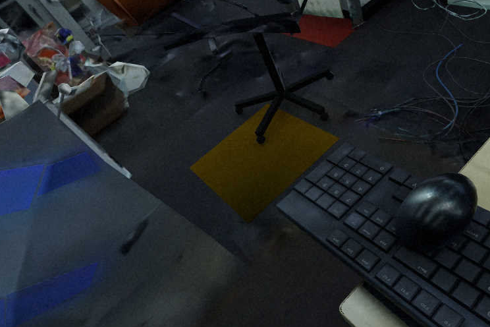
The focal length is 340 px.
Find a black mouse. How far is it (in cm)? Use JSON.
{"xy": [429, 208], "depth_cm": 30.3}
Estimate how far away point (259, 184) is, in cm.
161.7
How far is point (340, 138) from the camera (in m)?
1.646
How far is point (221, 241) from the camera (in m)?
1.466
